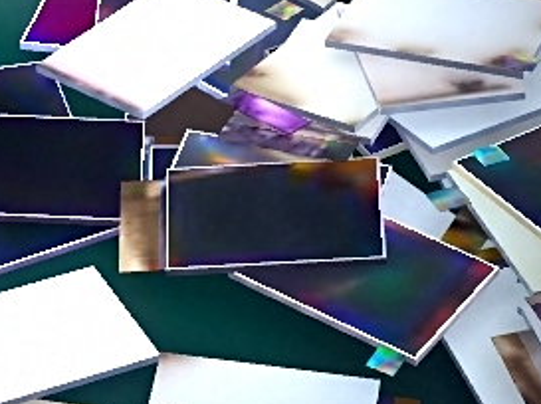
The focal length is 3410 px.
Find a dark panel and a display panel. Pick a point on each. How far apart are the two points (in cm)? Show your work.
Dark panel: pixel (290, 214), depth ≈ 99.3 cm
Display panel: pixel (278, 84), depth ≈ 103.3 cm
Difference in the image plane ≈ 3.8 cm
Depth difference = 103.3 - 99.3 = 4.0 cm
Distance = sqrt(difference in the image plane^2 + depth difference^2) = sqrt(3.8^2 + 4.0^2) = 5.5 cm
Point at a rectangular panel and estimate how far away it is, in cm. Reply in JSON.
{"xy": [26, 171], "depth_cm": 102.2}
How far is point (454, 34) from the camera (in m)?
1.043
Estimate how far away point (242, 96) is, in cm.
102.8
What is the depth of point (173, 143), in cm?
103.4
